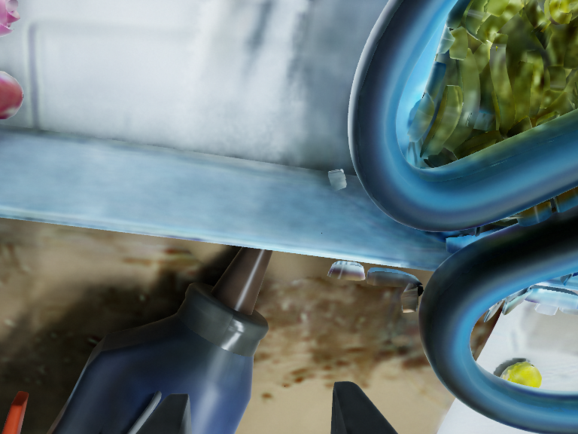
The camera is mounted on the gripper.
In this picture, how far from the camera is the surface at (476,64)?
A: 9 cm B: 13 cm
B
Tell me how far into the scene the small red ball at (7,98) sits, measured from the camera.
A: 14 cm B: 7 cm
A
i need the depth for the surface at (208,395)
A: 10 cm B: 15 cm
B
Tell me the distance between the camera and the surface at (53,406).
A: 9 cm B: 18 cm C: 38 cm
B
From where this photo was taken, how far away is the surface at (260,198)?
A: 14 cm B: 27 cm
A
